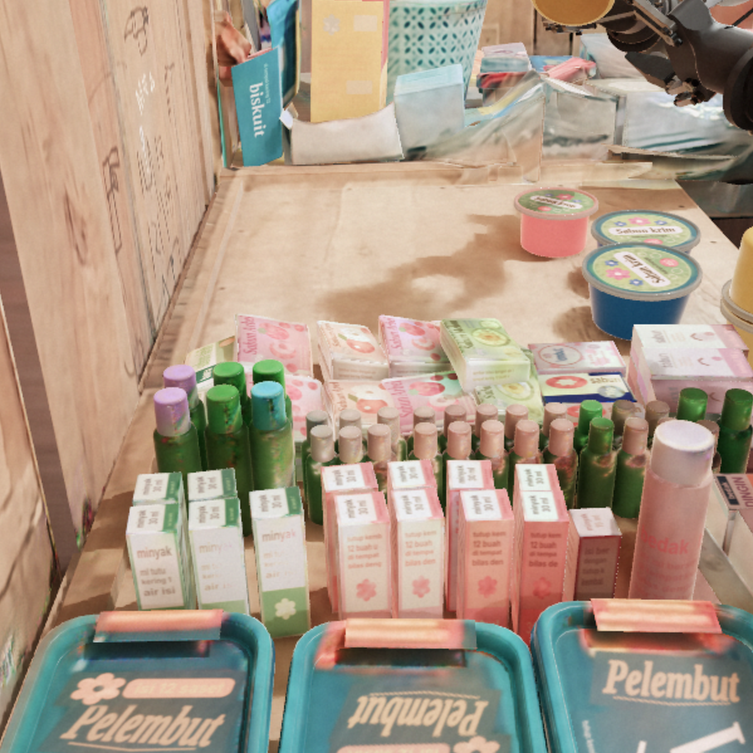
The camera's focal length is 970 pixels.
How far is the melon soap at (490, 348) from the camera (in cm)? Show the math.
Real size ≈ 5.9 cm
Endpoints: (447, 357), (517, 344)
Size in pixels = sqrt((517 - 447)^2 + (357 - 344)^2) = 71 px
Distance from the camera = focal length * real size / size in pixels = 970 * 5.9 / 71 = 80.6 cm
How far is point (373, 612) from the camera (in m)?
0.60
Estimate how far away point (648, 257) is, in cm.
97.6
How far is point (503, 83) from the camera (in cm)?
150.0
